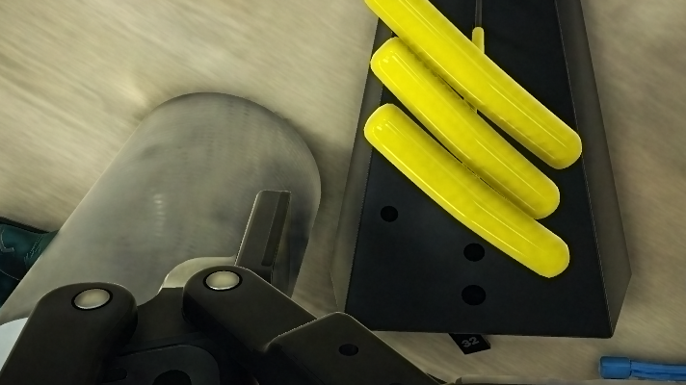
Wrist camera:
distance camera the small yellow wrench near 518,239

The small yellow wrench near 518,239 sits 0.222m from the camera.

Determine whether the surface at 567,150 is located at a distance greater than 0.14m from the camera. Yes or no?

yes

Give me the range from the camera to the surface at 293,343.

The z-distance from the camera to the surface at 293,343 is 0.091m.

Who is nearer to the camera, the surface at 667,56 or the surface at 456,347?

Between the surface at 667,56 and the surface at 456,347, the one more in the foreground is the surface at 667,56.

